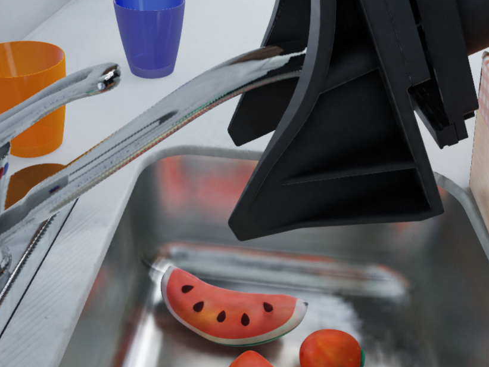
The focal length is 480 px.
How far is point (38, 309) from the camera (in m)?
0.282
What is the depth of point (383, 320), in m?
0.462
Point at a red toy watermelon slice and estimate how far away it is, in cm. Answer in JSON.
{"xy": [233, 321], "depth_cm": 41.8}
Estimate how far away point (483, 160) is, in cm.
34.7
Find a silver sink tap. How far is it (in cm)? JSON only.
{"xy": [151, 126], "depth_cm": 22.6}
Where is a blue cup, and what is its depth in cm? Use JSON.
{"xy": [155, 24], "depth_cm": 49.2}
